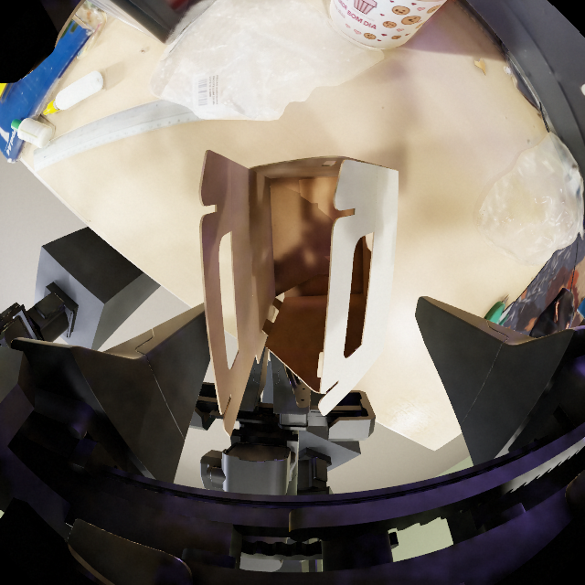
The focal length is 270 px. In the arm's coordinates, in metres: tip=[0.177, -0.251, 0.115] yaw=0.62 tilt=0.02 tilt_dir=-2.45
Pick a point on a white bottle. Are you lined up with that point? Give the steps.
White bottle: pixel (43, 132)
Going straight down, the gripper lands at: (308, 233)
Error right in the image ≈ -0.298 m
Error up in the image ≈ 0.156 m
Image right, in the arm's axes = (cos(yaw), sin(yaw)) = (cos(0.62), sin(0.62)) = (0.814, 0.581)
Image up, in the arm's axes = (-sin(yaw), cos(yaw)) = (-0.581, 0.814)
Move = error right · image right + error up · image up = -0.298 · (0.814, 0.581) + 0.156 · (-0.581, 0.814) = (-0.333, -0.046) m
New position = tip + move = (0.177, -0.251) + (-0.333, -0.046) = (-0.156, -0.297) m
Length of the move = √((-0.333)² + (-0.046)²) = 0.336 m
Lined up (within 0.02 m)? 0.336 ≥ 0.02, so no
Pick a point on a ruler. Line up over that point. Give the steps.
Ruler: pixel (75, 143)
Going straight down, the gripper lands at: (308, 233)
Error right in the image ≈ -0.259 m
Error up in the image ≈ 0.128 m
Image right, in the arm's axes = (cos(yaw), sin(yaw)) = (cos(0.62), sin(0.62)) = (0.814, 0.581)
Image up, in the arm's axes = (-sin(yaw), cos(yaw)) = (-0.581, 0.814)
Move = error right · image right + error up · image up = -0.259 · (0.814, 0.581) + 0.128 · (-0.581, 0.814) = (-0.285, -0.046) m
New position = tip + move = (0.177, -0.251) + (-0.285, -0.046) = (-0.108, -0.297) m
Length of the move = √((-0.285)² + (-0.046)²) = 0.289 m
Lined up before moving (within 0.02 m)? 0.289 ≥ 0.02, so no
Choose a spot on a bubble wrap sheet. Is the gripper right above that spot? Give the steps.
Bubble wrap sheet: pixel (239, 82)
Going straight down, the gripper lands at: (308, 233)
Error right in the image ≈ -0.057 m
Error up in the image ≈ 0.144 m
Image right, in the arm's axes = (cos(yaw), sin(yaw)) = (cos(0.62), sin(0.62)) = (0.814, 0.581)
Image up, in the arm's axes = (-sin(yaw), cos(yaw)) = (-0.581, 0.814)
Move = error right · image right + error up · image up = -0.057 · (0.814, 0.581) + 0.144 · (-0.581, 0.814) = (-0.130, 0.084) m
New position = tip + move = (0.177, -0.251) + (-0.130, 0.084) = (0.047, -0.167) m
Length of the move = √((-0.130)² + 0.084²) = 0.155 m
Lined up (within 0.02 m)? 0.155 ≥ 0.02, so no
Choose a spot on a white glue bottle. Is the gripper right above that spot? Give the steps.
White glue bottle: pixel (82, 91)
Going straight down, the gripper lands at: (308, 233)
Error right in the image ≈ -0.230 m
Error up in the image ≈ 0.181 m
Image right, in the arm's axes = (cos(yaw), sin(yaw)) = (cos(0.62), sin(0.62)) = (0.814, 0.581)
Image up, in the arm's axes = (-sin(yaw), cos(yaw)) = (-0.581, 0.814)
Move = error right · image right + error up · image up = -0.230 · (0.814, 0.581) + 0.181 · (-0.581, 0.814) = (-0.292, 0.014) m
New position = tip + move = (0.177, -0.251) + (-0.292, 0.014) = (-0.115, -0.237) m
Length of the move = √((-0.292)² + 0.014²) = 0.292 m
Lined up (within 0.02 m)? 0.292 ≥ 0.02, so no
